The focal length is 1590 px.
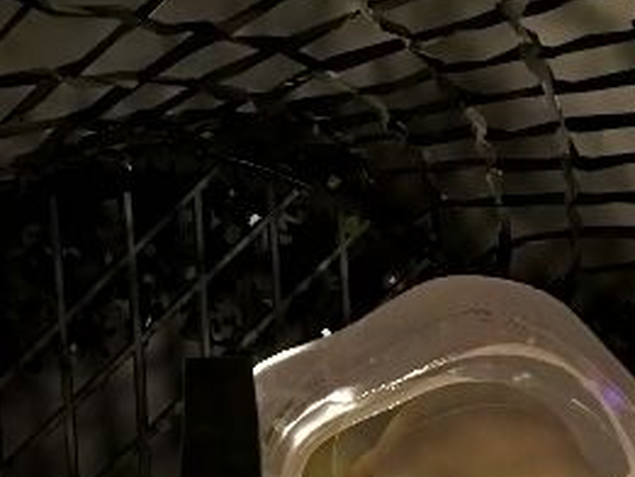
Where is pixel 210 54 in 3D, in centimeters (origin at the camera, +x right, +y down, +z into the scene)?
(-1.3, -2.2, 19.0)

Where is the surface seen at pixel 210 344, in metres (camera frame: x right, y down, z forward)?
(-0.013, 0.013, 0.188)

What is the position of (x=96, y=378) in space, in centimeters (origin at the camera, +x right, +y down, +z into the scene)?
(-2.6, 1.6, 18.5)

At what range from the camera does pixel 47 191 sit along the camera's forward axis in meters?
0.182

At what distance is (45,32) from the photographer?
0.607ft

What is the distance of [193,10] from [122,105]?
0.046ft

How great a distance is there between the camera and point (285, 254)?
19.1cm

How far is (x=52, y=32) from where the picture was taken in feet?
0.607

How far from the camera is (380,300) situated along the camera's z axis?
0.192 metres

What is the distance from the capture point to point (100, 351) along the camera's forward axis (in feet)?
0.608

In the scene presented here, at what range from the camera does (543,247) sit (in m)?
0.202

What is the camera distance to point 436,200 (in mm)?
186

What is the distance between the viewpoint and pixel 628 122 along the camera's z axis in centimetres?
14.3
